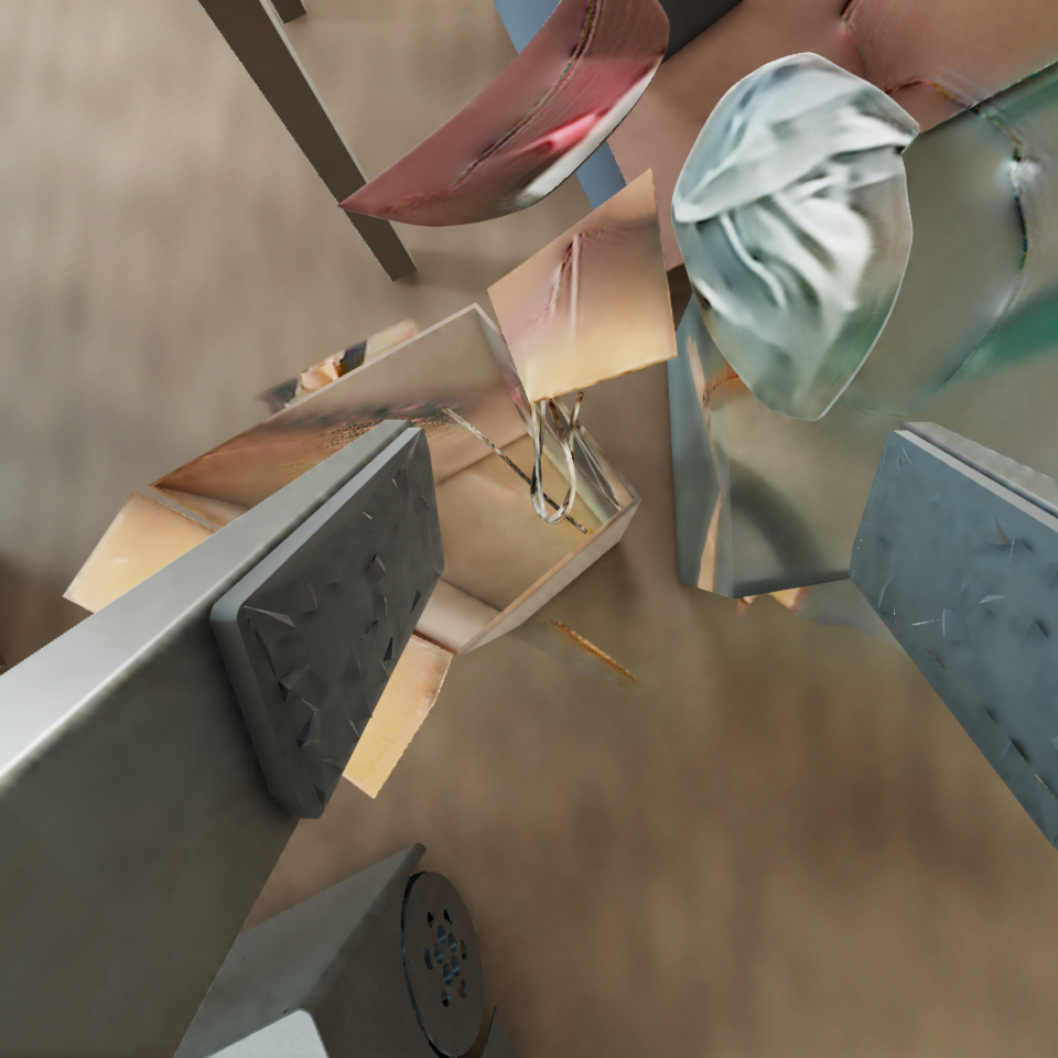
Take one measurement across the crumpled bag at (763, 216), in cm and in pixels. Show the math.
Actual span ≈ 16.0 cm
Opposite edges: (680, 175), (901, 285)
Span in pixels = sqrt((901 - 680)^2 + (285 - 175)^2) = 247 px
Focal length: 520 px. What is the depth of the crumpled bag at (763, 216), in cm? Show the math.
Distance = focal length * actual span / span in pixels = 520 * 16.0 / 247 = 33.7 cm
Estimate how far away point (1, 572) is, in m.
0.82
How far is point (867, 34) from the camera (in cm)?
43.8
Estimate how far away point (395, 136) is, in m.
0.86
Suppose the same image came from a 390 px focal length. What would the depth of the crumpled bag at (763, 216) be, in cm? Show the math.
Distance = focal length * actual span / span in pixels = 390 * 16.0 / 247 = 25.3 cm
